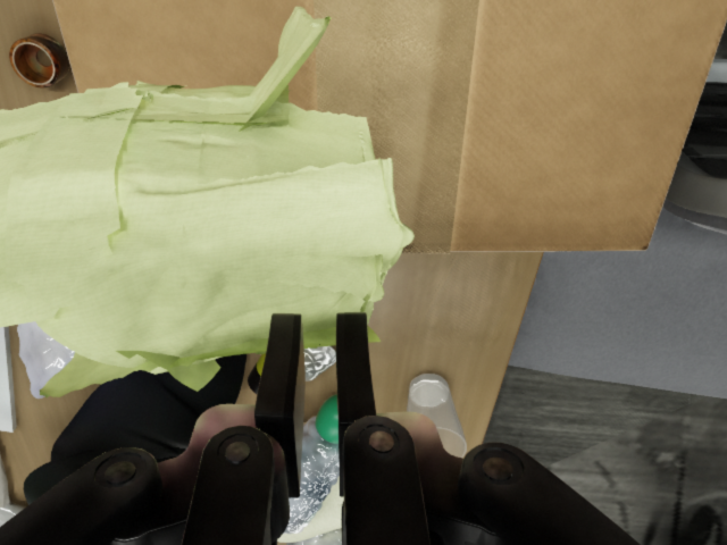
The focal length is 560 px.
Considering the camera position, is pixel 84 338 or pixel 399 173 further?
pixel 399 173

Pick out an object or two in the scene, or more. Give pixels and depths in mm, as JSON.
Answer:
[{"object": "hollow brown cylinder", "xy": [35, 41], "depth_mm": 534}, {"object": "light green cloth", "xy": [58, 224], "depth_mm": 147}]

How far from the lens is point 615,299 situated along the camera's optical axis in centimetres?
93.0

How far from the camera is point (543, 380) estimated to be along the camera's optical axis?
5.959 ft

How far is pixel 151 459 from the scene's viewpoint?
0.092 metres

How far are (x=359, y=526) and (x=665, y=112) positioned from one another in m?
0.321

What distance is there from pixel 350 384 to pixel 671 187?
58.8 centimetres

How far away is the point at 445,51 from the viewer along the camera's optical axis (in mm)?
306

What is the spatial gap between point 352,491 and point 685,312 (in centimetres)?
100.7

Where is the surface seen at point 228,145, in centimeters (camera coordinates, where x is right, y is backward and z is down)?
(-4.2, -17.3, -3.9)

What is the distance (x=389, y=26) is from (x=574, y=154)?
0.434ft

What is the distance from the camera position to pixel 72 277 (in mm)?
144

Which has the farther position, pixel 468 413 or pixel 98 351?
pixel 468 413

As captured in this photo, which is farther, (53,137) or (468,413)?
(468,413)

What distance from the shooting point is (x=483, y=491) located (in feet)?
0.289

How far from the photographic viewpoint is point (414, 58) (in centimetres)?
30.8

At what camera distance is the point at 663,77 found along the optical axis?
0.313 m

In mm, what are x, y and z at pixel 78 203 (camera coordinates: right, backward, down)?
(-77, -149, -18)
